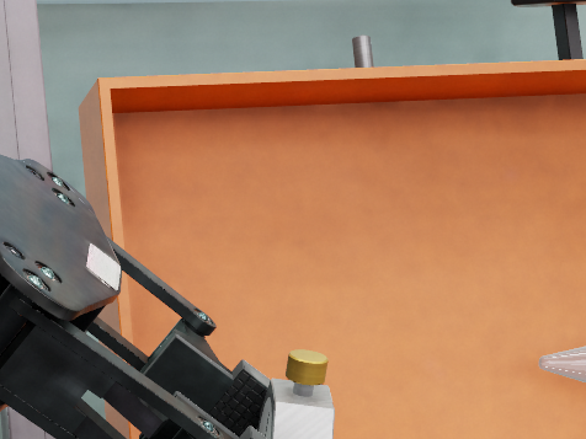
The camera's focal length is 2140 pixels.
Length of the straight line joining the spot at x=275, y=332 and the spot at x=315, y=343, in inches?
A string stretched from the spot at x=275, y=332 to the spot at x=315, y=343 would measure 0.5 in.
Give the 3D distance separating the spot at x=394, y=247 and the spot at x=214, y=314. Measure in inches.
The estimated distance from the spot at x=214, y=314 to the spot at x=394, y=247 is 2.1 in.
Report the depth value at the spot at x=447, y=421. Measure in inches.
The photo places the spot at x=447, y=421 at a depth of 23.0 in.
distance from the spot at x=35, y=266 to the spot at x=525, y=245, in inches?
Taking depth into account, the spot at x=35, y=266 and the spot at x=525, y=245 are 9.5 in apart.
